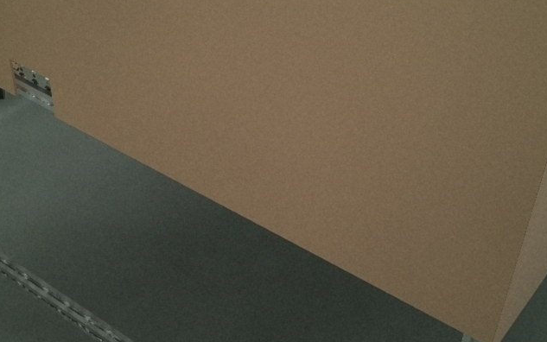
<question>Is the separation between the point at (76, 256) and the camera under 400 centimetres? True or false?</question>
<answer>true</answer>
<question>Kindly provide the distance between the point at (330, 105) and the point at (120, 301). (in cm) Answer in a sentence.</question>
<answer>My estimate is 114 centimetres.</answer>
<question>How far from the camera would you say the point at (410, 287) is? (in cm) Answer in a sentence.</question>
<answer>It's roughly 105 centimetres from the lens.</answer>
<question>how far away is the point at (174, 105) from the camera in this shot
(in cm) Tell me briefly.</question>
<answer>Depth: 115 centimetres.</answer>
